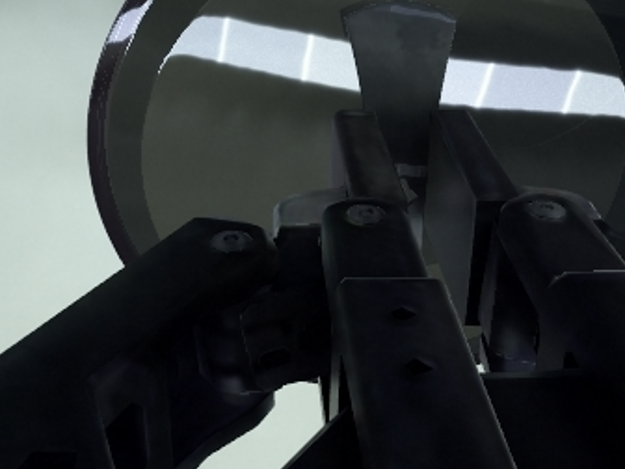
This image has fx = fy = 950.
Input: depth of pixel (58, 131)
Use inches. Round it. Reply in plain English.
Output: The z-distance from the camera to pixel (58, 131) is 12in.
Input: Is the gap between the camera and pixel (410, 417) smaller than 6in? (Y/N)
Output: Y
Input: how far apart pixel (467, 278) and pixel (26, 34)
Use inches. Round it. Reply in plain English.
Output: The estimated distance from pixel (26, 34) to pixel (467, 278) is 8in.
Input: Q: distance between pixel (58, 131) and pixel (134, 455) in inches? Round it. Reply in plain English.
Output: Between pixel (58, 131) and pixel (134, 455), the distance is 9in.
